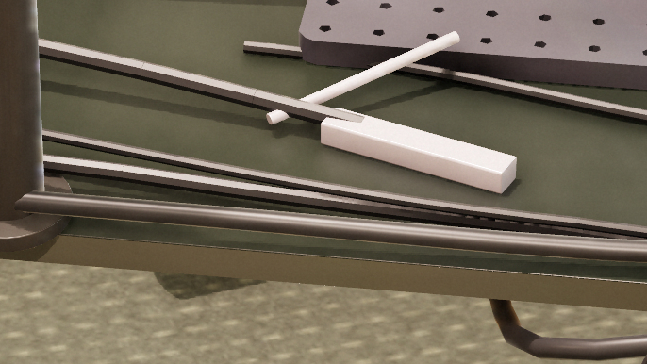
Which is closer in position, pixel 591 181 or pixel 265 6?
pixel 591 181

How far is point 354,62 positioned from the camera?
6.045 feet

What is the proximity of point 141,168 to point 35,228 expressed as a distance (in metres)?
0.059

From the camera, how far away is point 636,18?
185.8 cm

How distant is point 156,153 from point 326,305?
4.051 ft

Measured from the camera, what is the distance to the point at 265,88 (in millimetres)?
1830

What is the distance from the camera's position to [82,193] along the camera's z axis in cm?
175.2

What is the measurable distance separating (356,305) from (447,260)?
126.4 centimetres

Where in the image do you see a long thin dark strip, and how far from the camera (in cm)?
(343, 204), 172.6 cm

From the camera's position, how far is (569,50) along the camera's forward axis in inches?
72.16

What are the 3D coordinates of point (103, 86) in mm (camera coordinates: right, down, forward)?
(-103, -45, 1830)

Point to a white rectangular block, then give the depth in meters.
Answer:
(389,145), 1.768 meters

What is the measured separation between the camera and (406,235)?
169.8 cm

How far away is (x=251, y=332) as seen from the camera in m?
2.941

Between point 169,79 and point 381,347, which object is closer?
point 169,79

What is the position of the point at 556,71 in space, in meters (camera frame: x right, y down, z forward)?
(0.109, -0.052, 1.829)

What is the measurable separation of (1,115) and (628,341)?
288mm

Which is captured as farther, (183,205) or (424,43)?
(424,43)

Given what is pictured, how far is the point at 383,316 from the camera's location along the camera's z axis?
2958 millimetres
